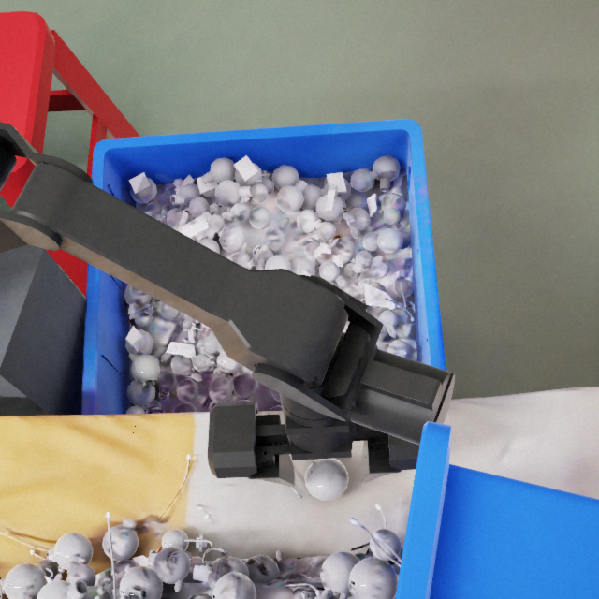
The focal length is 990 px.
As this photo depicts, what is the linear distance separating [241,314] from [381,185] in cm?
63.9

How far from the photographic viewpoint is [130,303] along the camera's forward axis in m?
1.229

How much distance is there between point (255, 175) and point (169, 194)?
0.433ft

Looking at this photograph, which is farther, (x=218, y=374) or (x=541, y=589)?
(x=218, y=374)

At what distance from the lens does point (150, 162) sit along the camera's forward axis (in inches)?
49.90

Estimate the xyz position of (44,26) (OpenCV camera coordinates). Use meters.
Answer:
(-0.379, -0.405, 1.472)

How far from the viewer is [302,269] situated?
3.938 feet

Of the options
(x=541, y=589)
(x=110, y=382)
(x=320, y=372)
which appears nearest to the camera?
(x=541, y=589)

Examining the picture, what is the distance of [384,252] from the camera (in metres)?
1.246

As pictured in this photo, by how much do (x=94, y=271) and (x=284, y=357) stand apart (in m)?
0.583

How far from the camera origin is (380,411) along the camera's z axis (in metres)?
0.699

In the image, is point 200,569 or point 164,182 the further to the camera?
point 164,182

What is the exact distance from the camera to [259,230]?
1.239 metres

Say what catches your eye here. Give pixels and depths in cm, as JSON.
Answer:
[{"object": "grey ball", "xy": [333, 478], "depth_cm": 87.2}]

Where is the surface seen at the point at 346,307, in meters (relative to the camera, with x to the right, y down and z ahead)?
(0.033, 0.006, 0.691)

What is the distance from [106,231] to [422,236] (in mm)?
590

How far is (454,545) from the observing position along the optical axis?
0.495 meters

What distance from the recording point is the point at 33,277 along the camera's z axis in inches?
40.14
